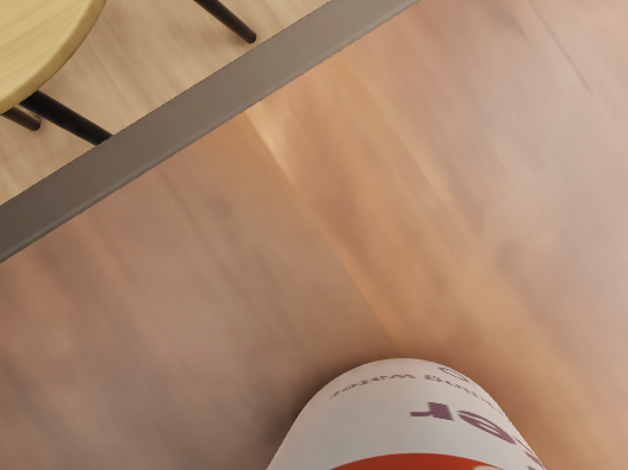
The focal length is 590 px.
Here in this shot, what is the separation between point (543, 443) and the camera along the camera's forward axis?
0.426 feet

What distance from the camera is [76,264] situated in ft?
0.479

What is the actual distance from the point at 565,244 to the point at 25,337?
125 millimetres

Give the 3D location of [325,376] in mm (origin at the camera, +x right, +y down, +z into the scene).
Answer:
(3, 32, 137)

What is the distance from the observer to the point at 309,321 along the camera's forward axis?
0.138 m

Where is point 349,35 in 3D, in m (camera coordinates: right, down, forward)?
(0.009, -0.047, 0.138)

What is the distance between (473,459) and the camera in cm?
6.4

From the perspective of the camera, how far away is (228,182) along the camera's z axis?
0.465 feet

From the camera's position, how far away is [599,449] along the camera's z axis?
12.8 centimetres

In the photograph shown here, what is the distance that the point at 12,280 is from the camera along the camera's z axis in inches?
5.83

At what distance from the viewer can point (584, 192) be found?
130 millimetres

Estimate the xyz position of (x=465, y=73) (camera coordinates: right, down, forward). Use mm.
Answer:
(36, -38, 135)

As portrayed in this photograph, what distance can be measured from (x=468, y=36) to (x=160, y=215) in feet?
0.273

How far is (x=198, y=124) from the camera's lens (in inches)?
5.60

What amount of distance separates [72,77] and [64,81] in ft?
0.037

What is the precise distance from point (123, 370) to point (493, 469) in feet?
0.335
